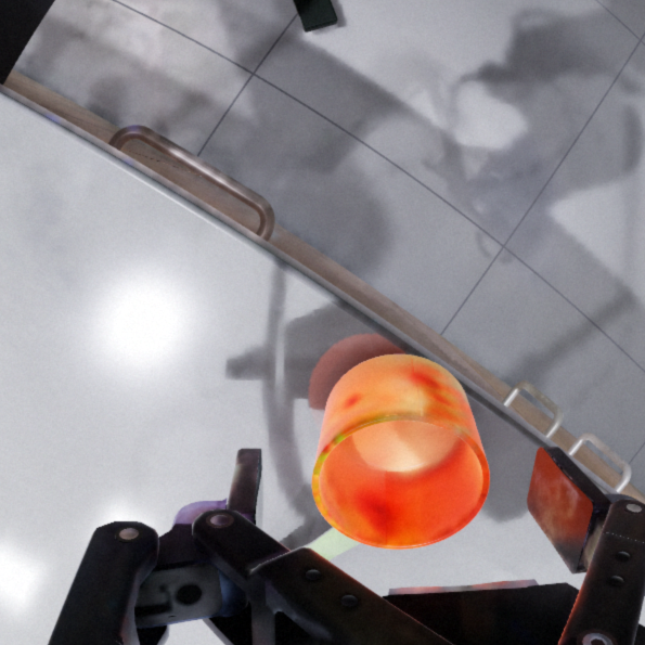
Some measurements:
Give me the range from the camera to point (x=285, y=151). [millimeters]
1071 mm
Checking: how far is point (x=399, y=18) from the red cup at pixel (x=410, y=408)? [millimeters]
1084 mm
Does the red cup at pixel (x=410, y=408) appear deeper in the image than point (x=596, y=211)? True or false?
False
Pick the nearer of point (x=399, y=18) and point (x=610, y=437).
Point (x=399, y=18)
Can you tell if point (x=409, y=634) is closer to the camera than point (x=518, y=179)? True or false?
True
